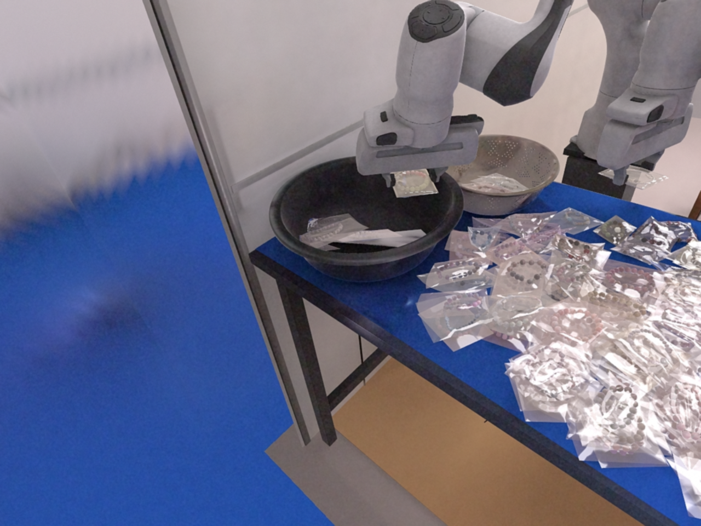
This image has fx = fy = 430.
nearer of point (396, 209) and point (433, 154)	point (433, 154)
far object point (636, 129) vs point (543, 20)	point (636, 129)
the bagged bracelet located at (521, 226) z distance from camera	0.814 m
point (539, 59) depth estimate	0.547 m
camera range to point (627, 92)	0.703 m
